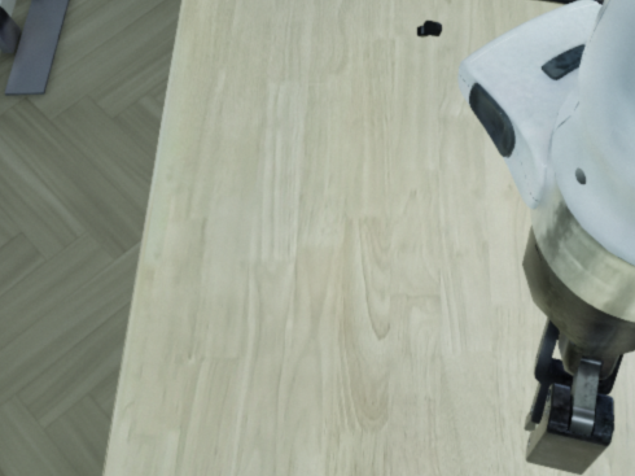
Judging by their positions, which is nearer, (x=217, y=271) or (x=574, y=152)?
(x=574, y=152)

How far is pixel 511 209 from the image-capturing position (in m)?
1.13

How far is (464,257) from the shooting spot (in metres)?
1.11

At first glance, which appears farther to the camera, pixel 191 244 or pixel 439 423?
pixel 191 244

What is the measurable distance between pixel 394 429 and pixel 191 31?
22.79 inches

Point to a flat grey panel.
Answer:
(42, 48)

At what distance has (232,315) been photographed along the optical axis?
1114 mm

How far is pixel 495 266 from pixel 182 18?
20.72 inches

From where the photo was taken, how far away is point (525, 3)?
1.27 metres

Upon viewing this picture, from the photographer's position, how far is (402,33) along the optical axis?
1274 millimetres

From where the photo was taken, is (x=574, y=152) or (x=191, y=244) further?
(x=191, y=244)

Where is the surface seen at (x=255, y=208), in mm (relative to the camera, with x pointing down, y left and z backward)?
(-33, 67, -1178)

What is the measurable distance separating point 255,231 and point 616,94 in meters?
0.89

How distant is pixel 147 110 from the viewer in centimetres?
217.6

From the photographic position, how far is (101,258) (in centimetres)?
201.1

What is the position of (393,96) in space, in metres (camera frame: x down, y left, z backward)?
(-0.163, -0.087, -1.227)

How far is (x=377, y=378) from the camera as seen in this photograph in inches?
41.48

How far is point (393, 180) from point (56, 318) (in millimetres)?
985
